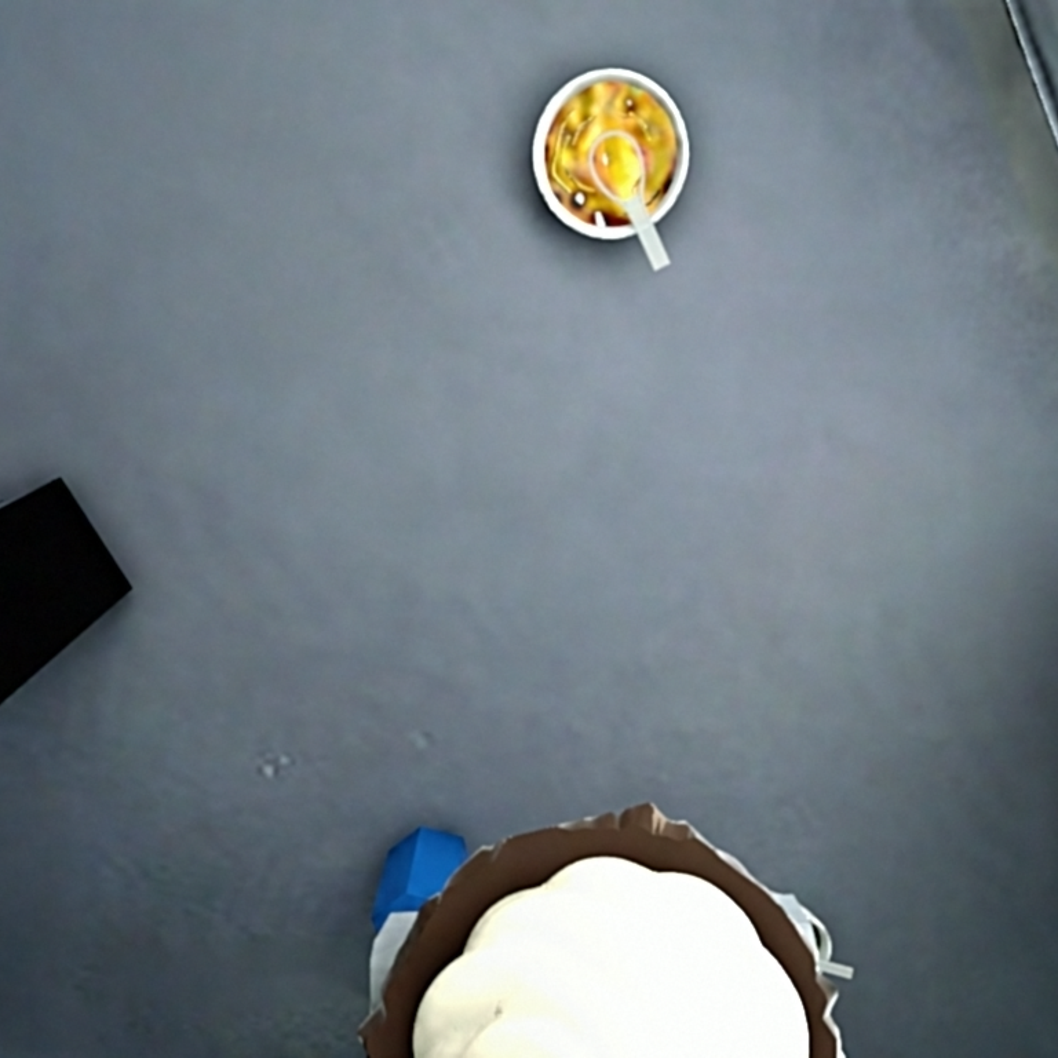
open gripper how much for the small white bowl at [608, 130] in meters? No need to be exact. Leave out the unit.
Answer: 0.04
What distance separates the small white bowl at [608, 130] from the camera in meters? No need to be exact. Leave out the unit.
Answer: 0.21
